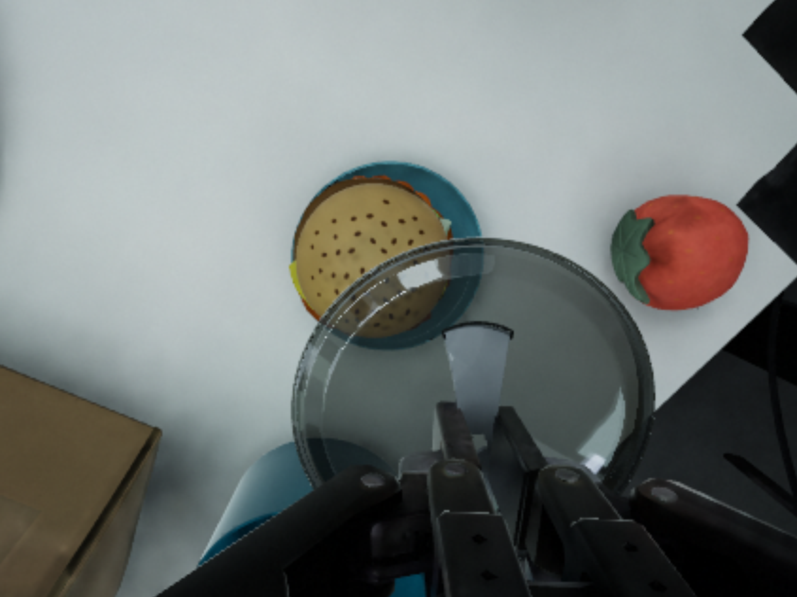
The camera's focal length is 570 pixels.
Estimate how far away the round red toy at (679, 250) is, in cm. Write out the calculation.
True size ≈ 5.1 cm
Endpoints: (679, 194), (679, 309)
Size in the image = 309 - 194 = 115 px
Depth = focal length * true size / size in the image = 570 * 5.1 / 115 = 25.3 cm
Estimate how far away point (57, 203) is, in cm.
29.4
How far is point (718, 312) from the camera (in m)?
0.298
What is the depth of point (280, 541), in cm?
9.9
